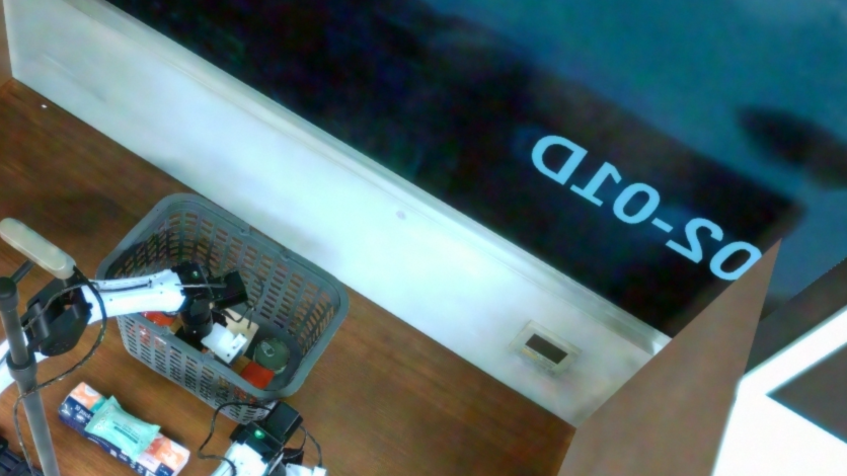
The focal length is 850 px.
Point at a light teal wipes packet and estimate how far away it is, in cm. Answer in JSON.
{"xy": [125, 423], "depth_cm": 161.8}
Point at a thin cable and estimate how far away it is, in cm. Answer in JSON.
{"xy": [24, 451], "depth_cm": 128.5}
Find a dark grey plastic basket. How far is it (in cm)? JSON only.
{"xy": [281, 391], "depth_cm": 152.5}
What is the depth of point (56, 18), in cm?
188.2
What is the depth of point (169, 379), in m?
1.770
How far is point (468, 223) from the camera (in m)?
1.698
